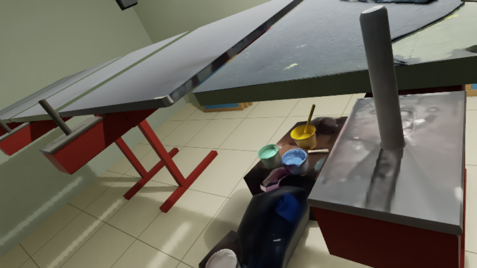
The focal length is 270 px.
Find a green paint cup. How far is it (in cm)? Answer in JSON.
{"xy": [267, 151], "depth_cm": 118.7}
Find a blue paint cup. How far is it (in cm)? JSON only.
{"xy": [297, 155], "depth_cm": 110.0}
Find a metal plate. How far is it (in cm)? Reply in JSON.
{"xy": [392, 178], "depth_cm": 11.5}
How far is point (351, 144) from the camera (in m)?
0.143
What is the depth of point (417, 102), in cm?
15.0
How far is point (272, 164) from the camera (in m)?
1.132
